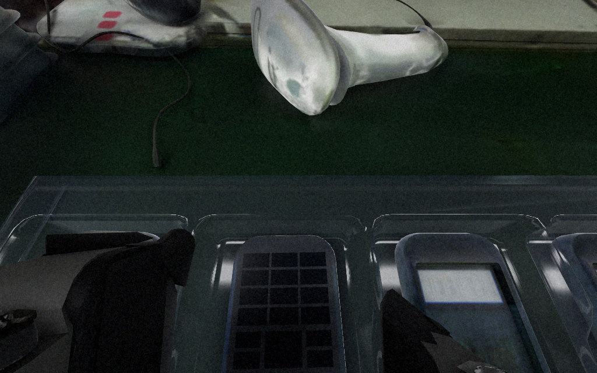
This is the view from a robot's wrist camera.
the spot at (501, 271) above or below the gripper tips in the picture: Above.
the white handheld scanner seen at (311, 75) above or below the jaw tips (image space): Above.
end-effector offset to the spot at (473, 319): 88mm to the right, then 13mm down, then 18mm forward.
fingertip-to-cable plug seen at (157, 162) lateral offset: 94mm to the left.
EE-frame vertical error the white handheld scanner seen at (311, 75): 126mm up.
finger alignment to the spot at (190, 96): 90mm to the left, then 138mm up.
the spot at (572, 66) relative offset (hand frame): 270mm to the right, then 176mm up, then 96mm forward.
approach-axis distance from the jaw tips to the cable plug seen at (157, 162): 55mm.
